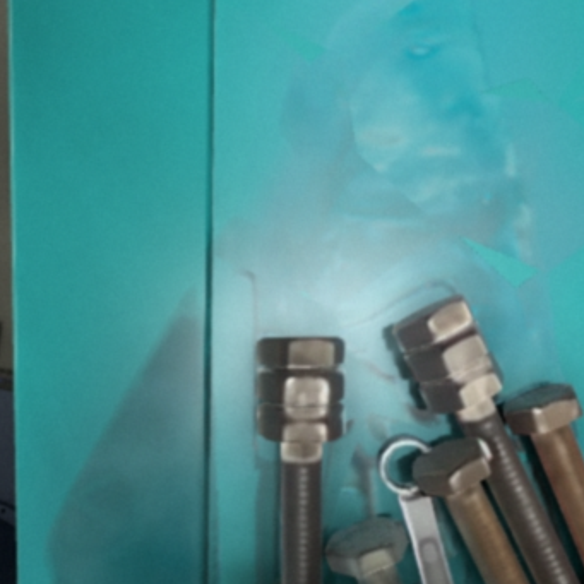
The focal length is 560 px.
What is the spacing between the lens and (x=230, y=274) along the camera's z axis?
0.139m

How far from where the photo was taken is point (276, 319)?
138 millimetres

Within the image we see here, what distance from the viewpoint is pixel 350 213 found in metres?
0.142

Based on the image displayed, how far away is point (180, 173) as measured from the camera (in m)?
0.140

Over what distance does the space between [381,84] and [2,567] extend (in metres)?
0.671

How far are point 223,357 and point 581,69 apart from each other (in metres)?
0.110

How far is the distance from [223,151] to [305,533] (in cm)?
9.3

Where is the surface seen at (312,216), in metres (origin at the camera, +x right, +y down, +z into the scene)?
(0.005, -0.017, 0.141)

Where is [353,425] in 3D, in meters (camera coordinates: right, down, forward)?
(0.015, 0.034, 0.137)

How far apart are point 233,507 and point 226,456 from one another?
13 mm

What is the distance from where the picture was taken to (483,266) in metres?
0.143

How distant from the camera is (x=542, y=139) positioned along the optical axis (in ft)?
0.481

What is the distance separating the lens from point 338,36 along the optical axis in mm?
146

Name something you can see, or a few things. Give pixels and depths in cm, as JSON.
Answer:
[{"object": "brownish long bolt", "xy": [451, 475], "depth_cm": 11.6}]

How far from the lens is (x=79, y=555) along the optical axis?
0.128 m
